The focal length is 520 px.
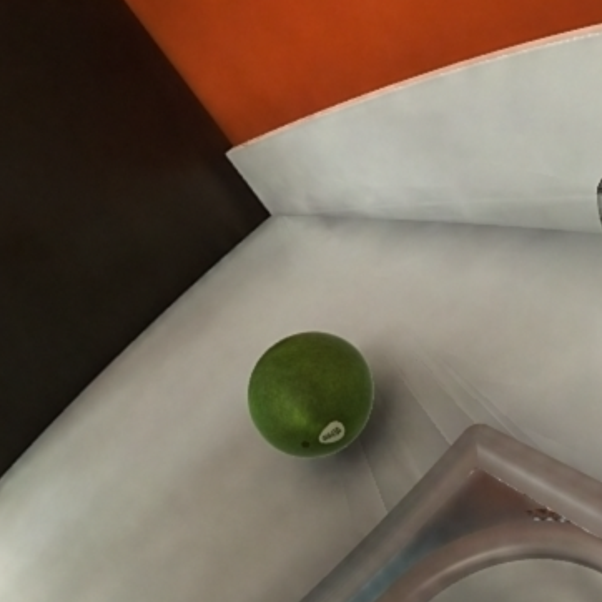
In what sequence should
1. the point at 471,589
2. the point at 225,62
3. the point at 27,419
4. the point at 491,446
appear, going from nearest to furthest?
the point at 471,589 → the point at 491,446 → the point at 225,62 → the point at 27,419

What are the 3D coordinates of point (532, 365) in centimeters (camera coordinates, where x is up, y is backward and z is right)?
(-2.7, -20.3, 9.7)

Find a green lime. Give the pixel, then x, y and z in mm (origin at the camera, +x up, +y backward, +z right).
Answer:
(330, 384), at (-35, -213, 12)

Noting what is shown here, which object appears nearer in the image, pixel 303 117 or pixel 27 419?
pixel 303 117

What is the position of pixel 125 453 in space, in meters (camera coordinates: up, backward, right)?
(-0.122, -0.399, -0.145)

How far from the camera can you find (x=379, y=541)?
0.591 ft

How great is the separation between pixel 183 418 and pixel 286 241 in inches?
9.56

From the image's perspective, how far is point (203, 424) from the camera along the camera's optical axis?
35.0 cm

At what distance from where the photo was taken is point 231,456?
297mm

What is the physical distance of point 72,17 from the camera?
548 mm

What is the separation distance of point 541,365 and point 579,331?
0.023 meters

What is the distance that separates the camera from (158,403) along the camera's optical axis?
43.3 cm

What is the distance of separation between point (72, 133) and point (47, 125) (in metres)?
0.034

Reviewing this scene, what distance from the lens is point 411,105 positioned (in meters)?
0.290

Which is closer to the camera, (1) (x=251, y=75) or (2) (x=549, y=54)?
(2) (x=549, y=54)

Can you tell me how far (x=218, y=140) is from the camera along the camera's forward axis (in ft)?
2.133

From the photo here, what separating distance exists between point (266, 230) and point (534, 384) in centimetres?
49.0

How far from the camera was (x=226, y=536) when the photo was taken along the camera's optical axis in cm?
24.2
